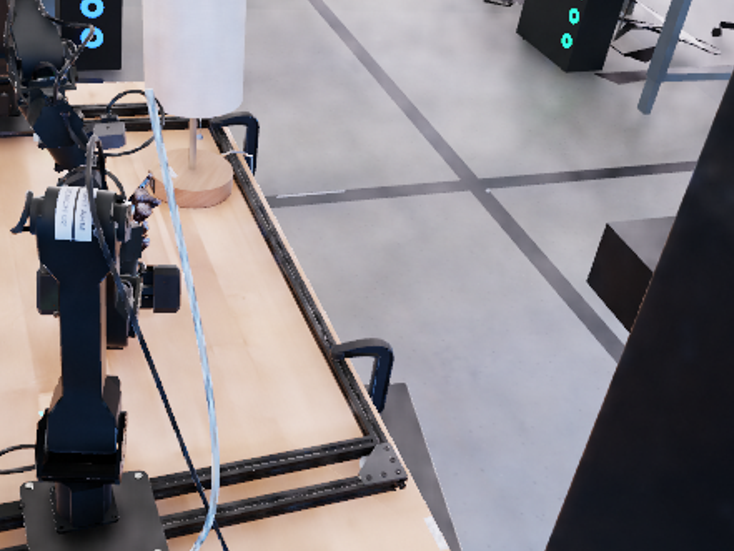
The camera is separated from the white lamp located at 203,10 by 1.47 metres.
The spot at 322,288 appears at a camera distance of 2.95 metres.
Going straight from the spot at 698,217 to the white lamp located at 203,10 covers 1.18 metres.
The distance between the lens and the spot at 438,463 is 2.46 metres.
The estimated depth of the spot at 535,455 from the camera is 2.53 metres.
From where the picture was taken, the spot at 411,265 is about 3.12 metres away.
